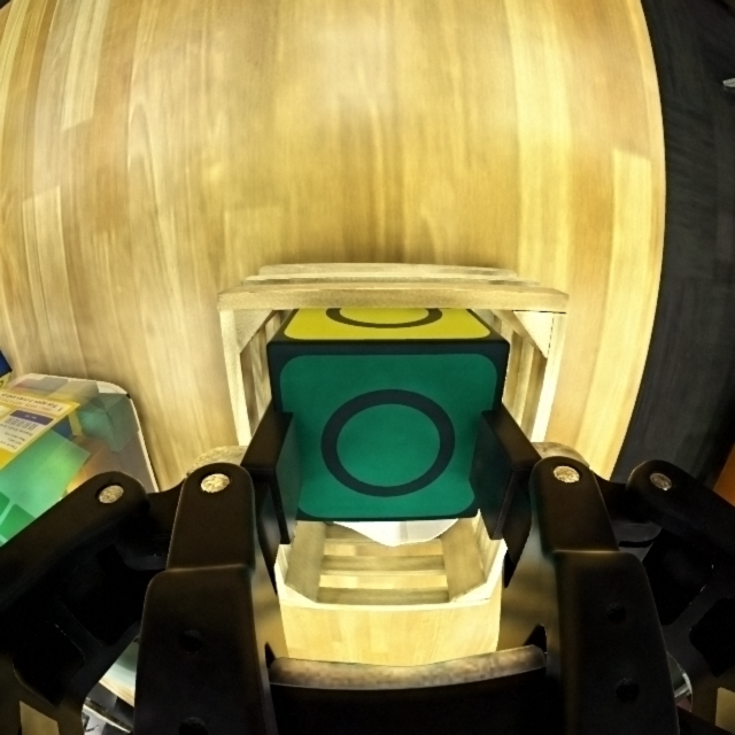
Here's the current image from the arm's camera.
> Please tell me the depth of the puzzle cube near column 386, row 430 as seen from the camera. Measure in cm. Return JSON.
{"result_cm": 8.3}
> Which lies at a shorter distance from the camera: the spot at pixel column 655, row 417 or the spot at pixel column 705, row 214? Return JSON.
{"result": "spot at pixel column 705, row 214"}
> Which has the lower depth value, the spot at pixel column 377, row 459 or the spot at pixel column 587, row 392? Return JSON.
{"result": "spot at pixel column 377, row 459"}
